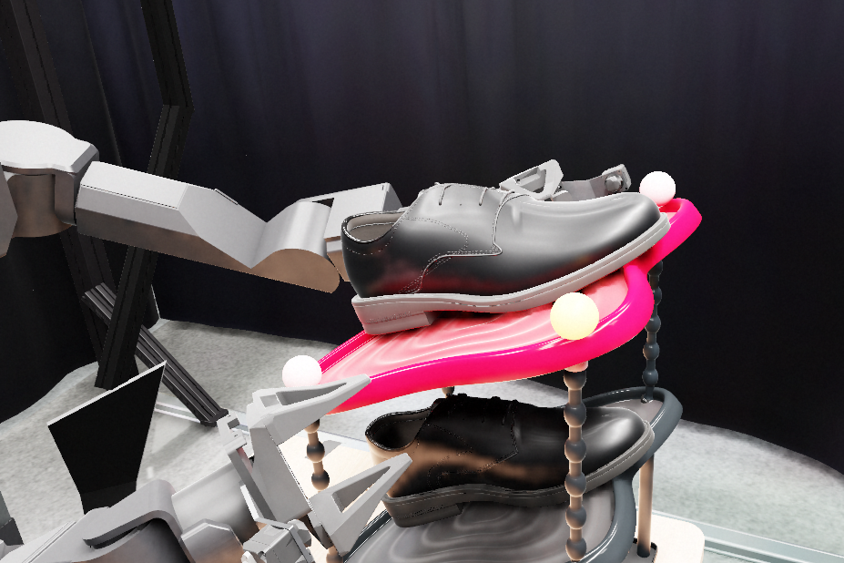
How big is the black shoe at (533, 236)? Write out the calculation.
Physical span ≈ 27.1 cm
Edges: (346, 268), (667, 215)
Span in pixels = sqrt((667 - 346)^2 + (268 - 215)^2) = 325 px
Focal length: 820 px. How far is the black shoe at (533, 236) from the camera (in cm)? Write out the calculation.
Depth = focal length * physical span / span in pixels = 820 * 27.1 / 325 = 68.4 cm
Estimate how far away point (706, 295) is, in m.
2.012
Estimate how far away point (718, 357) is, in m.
2.069
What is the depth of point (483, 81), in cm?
207.5
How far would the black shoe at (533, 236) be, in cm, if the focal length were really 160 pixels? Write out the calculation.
Depth = focal length * physical span / span in pixels = 160 * 27.1 / 325 = 13.3 cm
